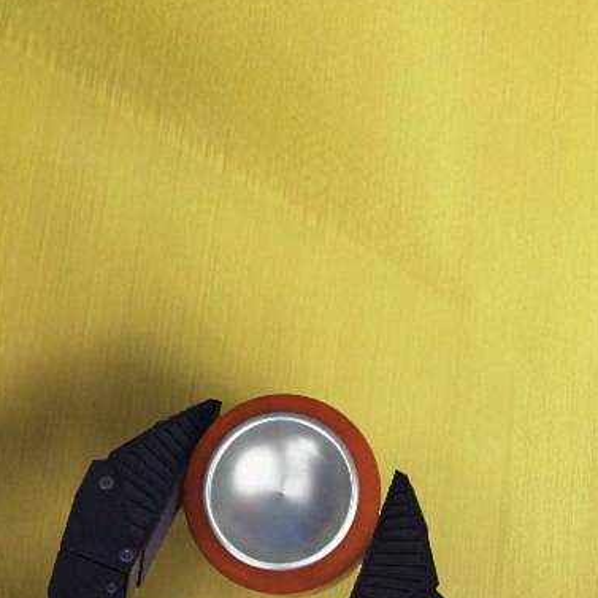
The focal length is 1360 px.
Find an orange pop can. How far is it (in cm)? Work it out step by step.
Position in the image: (267, 476)
Endpoints: (258, 591), (306, 396)
Span in pixels = √((306 - 258)² + (591 - 396)²) = 201 px
Physical span ≈ 6.5 cm
Depth = focal length · physical span / span in pixels = 1360 · 6.5 / 201 = 44.0 cm
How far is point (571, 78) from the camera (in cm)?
64.6
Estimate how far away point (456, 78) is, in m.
0.644
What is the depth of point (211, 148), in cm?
63.1
